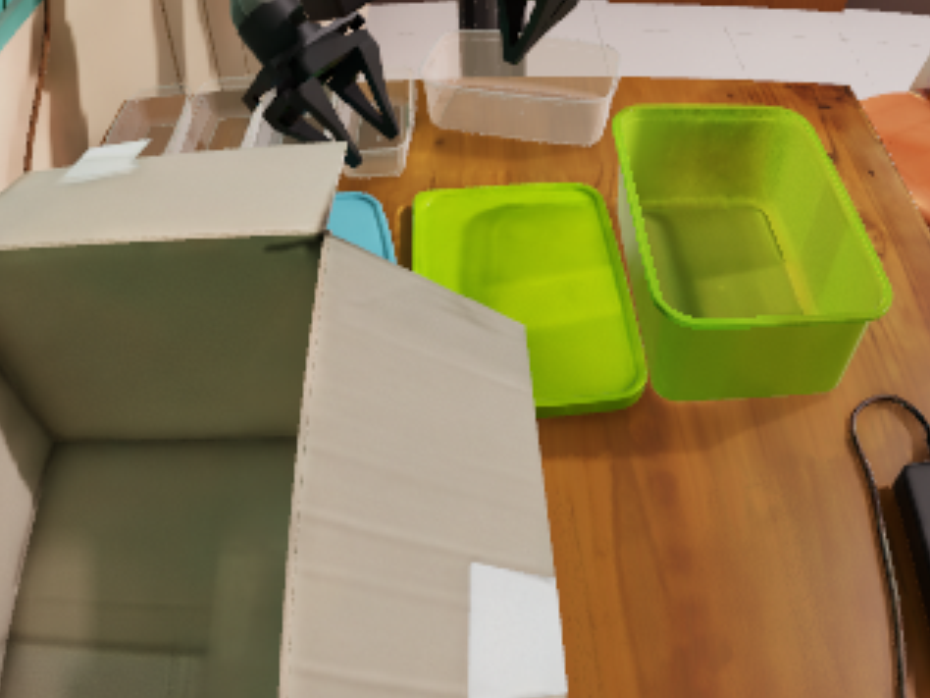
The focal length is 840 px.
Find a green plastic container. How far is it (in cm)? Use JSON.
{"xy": [734, 195], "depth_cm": 71.3}
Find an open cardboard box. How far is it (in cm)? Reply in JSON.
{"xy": [175, 522], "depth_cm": 49.4}
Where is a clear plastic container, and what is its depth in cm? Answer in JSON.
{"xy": [587, 75], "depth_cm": 81.0}
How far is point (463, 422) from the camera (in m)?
0.395
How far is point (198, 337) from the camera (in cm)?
46.4
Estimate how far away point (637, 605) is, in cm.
47.4
